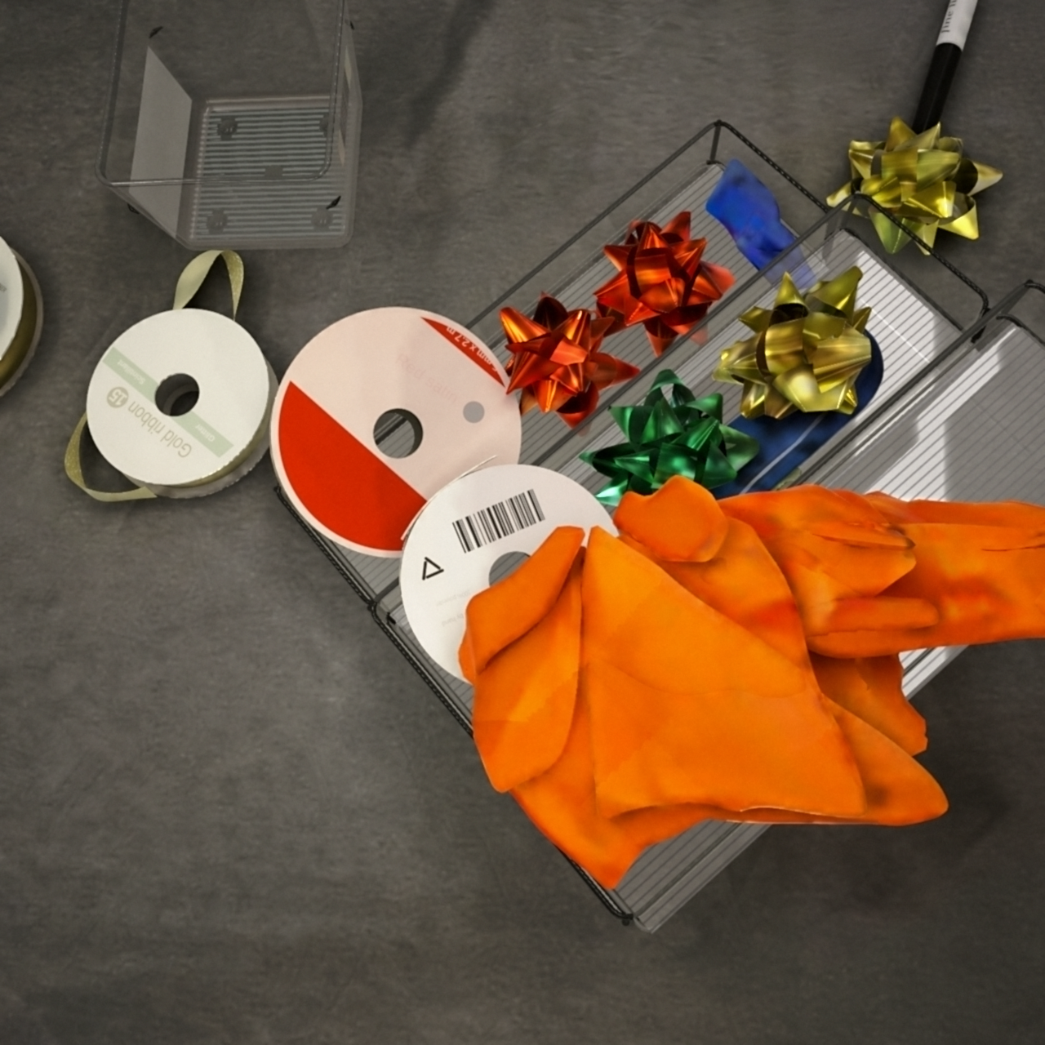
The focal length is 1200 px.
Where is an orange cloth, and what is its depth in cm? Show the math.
Pixel: (593, 703)
Endpoints: (732, 497), (802, 823)
Apparent size = √((802 - 732)² + (823 - 497)²) = 333 px
Real size ≈ 9.7 cm
Distance from the camera = focal length · real size / apparent size = 1200 · 9.7 / 333 = 35.0 cm
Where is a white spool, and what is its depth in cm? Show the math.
Pixel: (166, 362)
Endpoints: (94, 497), (250, 335)
Apparent size = √((250 - 94)² + (497 - 335)²) = 225 px
Real size ≈ 9.8 cm
Distance from the camera = focal length · real size / apparent size = 1200 · 9.8 / 225 = 52.3 cm
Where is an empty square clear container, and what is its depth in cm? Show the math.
Pixel: (255, 82)
Endpoints: (101, 125), (360, 125)
Apparent size = 360 - 101 = 259 px
Real size ≈ 11.2 cm
Distance from the camera = focal length · real size / apparent size = 1200 · 11.2 / 259 = 51.9 cm
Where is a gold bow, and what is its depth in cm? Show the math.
Pixel: (815, 356)
Endpoints: (721, 350), (868, 338)
Apparent size = √((868 - 721)² + (350 - 338)²) = 147 px
Real size ≈ 5.6 cm
Distance from the camera = focal length · real size / apparent size = 1200 · 5.6 / 147 = 45.7 cm
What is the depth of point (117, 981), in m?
0.484
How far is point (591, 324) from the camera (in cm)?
49.7
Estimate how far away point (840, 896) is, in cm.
46.4
